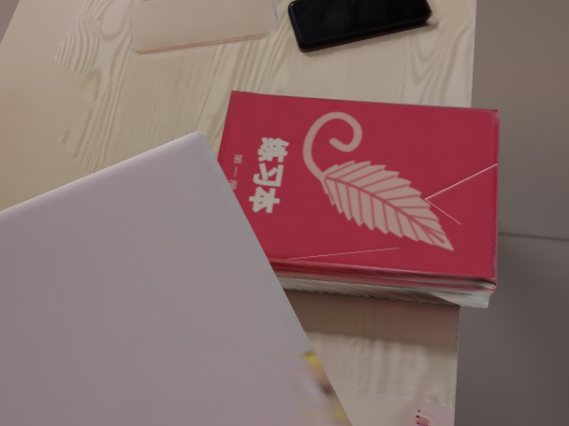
Input: Depth of the spot at (226, 259) from the viewer? (Unit: cm) Roughly is fine. Don't use digits.
Output: Sixty-four centimetres.
Input: i need the depth for the black phone at (399, 6)
(Unit: cm) Roughly is fine. Don't use digits.
Output: One hundred nineteen centimetres.
Input: camera to the spot at (269, 357) distance pls
(Unit: cm) Roughly is fine. Don't use digits.
Output: Fifty-nine centimetres.
